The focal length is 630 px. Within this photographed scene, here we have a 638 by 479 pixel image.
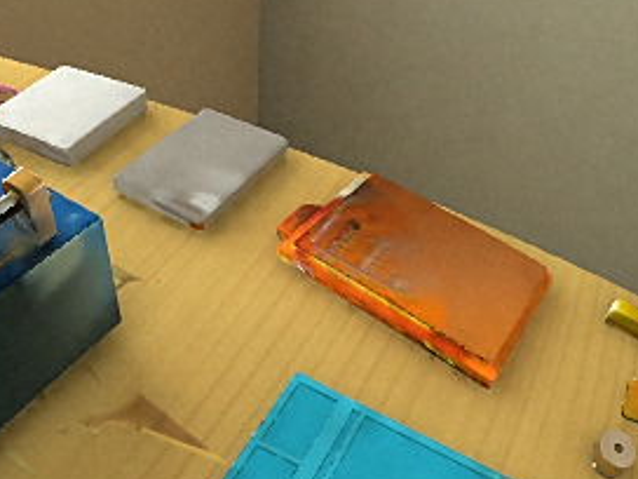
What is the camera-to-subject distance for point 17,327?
0.248 meters

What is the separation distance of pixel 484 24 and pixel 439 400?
109.6 centimetres

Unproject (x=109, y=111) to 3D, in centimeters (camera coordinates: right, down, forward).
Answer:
(-15.5, -9.8, 45.3)

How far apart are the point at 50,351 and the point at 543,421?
0.852 feet

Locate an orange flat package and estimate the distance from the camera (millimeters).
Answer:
(453, 282), 367 millimeters

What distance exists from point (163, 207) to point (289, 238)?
0.084 m

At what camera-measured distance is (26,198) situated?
0.774 ft

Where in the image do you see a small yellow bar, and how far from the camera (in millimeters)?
(632,322), 378 millimeters

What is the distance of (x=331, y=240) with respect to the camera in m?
0.380

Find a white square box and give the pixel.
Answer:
[48,111]

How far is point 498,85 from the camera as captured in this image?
1.316 meters

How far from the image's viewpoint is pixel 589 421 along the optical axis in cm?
32.9

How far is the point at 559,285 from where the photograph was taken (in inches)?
15.95

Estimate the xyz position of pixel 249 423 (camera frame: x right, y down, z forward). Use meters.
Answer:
(-0.032, 0.090, 0.301)

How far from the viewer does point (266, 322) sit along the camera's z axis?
35.0cm

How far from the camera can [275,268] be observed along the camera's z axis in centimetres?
38.1

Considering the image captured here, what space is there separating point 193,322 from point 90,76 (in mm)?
264
